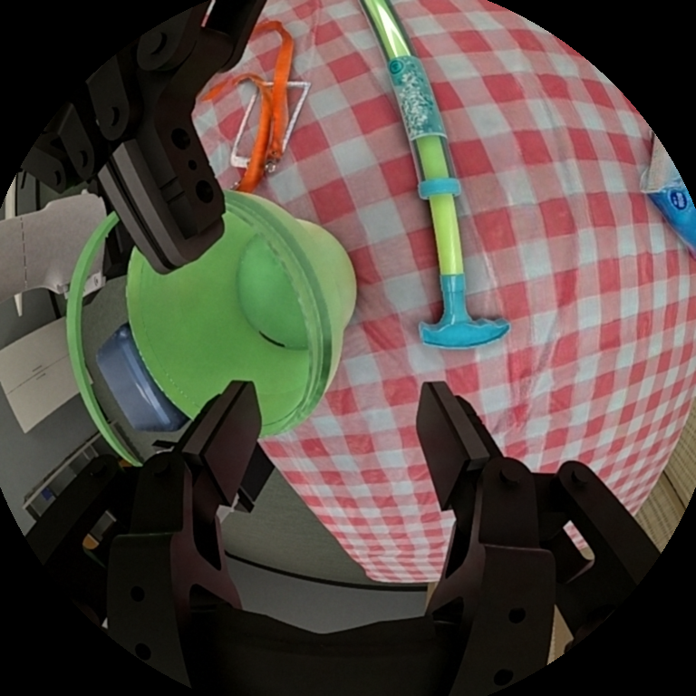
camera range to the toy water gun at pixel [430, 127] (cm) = 12.2
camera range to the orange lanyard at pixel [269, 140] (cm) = 17.0
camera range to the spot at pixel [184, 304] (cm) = 17.6
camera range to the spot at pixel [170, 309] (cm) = 16.3
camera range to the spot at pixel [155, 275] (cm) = 13.7
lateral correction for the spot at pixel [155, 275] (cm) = left by 12.7
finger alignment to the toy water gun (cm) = right by 5.9 / up by 13.9
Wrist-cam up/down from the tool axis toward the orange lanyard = up
